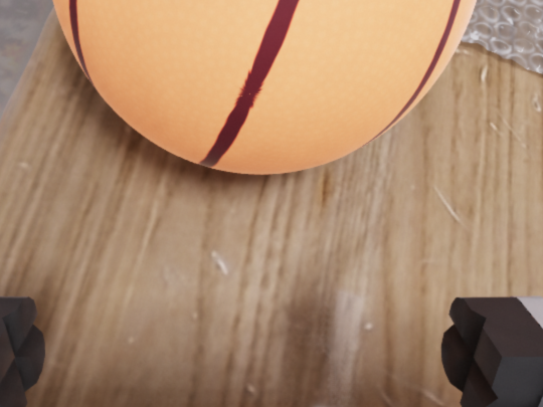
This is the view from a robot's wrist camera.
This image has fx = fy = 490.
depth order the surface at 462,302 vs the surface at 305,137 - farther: surface at 305,137
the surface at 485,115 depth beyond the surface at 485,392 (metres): 0.123
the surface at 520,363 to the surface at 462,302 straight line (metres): 0.015
